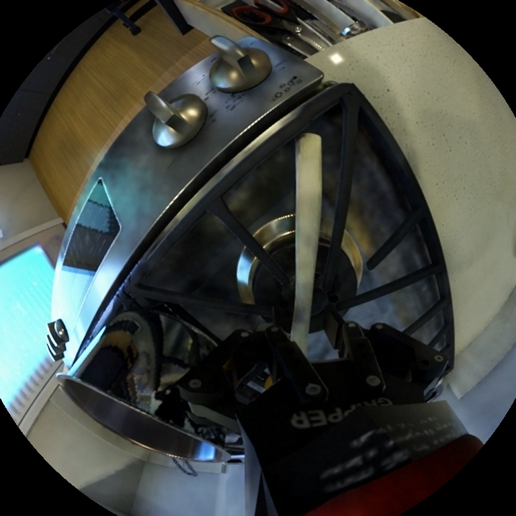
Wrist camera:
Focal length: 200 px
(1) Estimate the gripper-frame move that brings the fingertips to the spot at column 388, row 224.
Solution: Right 9.2 centimeters, up 8.1 centimeters and forward 2.3 centimeters
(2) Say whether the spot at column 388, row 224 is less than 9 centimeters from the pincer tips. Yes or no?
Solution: No
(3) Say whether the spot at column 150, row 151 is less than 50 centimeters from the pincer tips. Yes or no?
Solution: Yes
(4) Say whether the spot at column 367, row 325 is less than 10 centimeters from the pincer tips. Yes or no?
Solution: No
